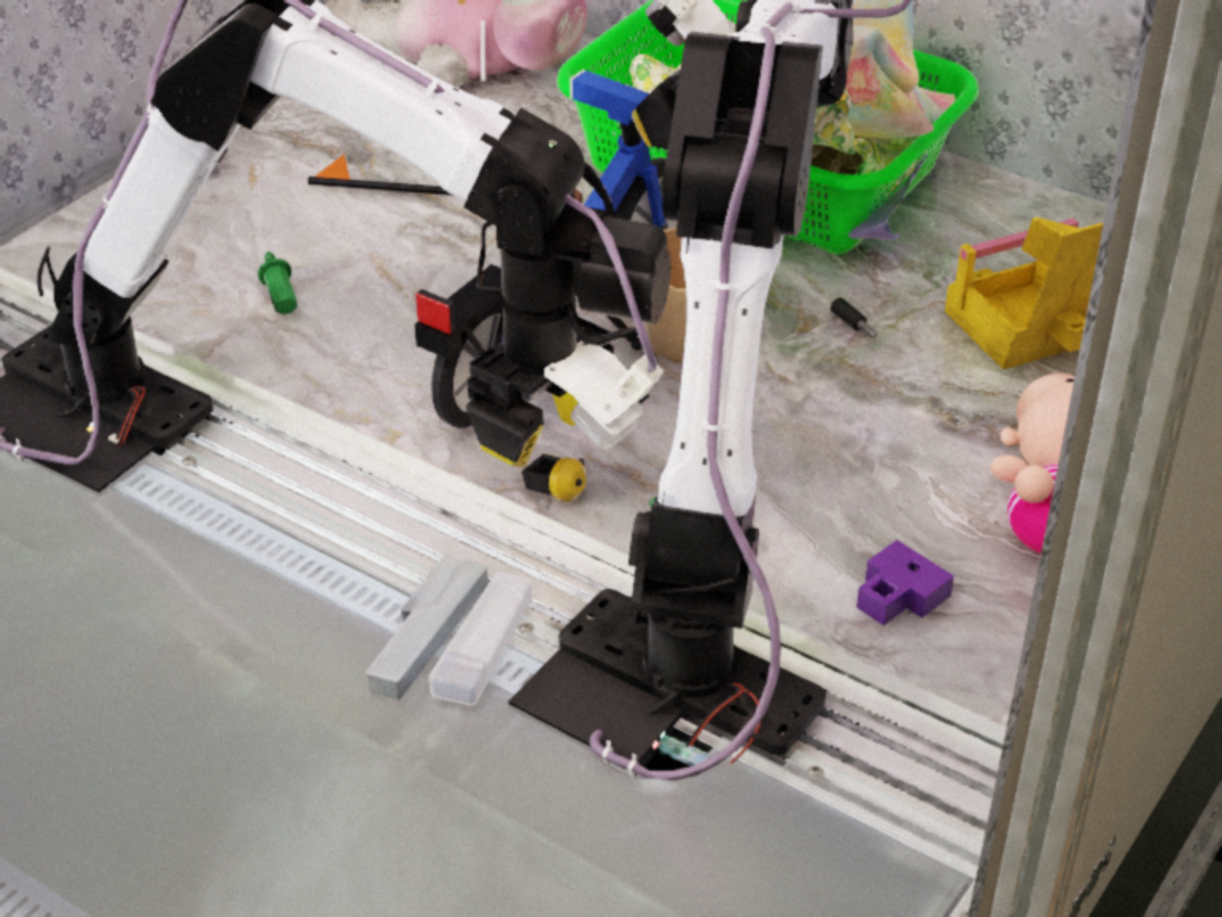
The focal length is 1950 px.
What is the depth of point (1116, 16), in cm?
185.3
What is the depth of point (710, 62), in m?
1.288
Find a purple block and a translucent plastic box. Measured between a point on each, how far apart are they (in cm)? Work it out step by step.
Purple block: at (891, 572), depth ≈ 152.1 cm
Translucent plastic box: at (482, 650), depth ≈ 145.3 cm
Difference across the image ≈ 31.8 cm
Depth difference = 152.1 - 145.3 = 6.8 cm
Straight-line distance = sqrt(difference across the image^2 + depth difference^2) = sqrt(31.8^2 + 6.8^2) = 32.5 cm
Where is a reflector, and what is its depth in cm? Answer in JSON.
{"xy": [444, 309], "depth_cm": 156.5}
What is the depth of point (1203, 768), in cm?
242.0
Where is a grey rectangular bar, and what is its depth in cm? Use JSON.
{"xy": [427, 632], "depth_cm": 147.0}
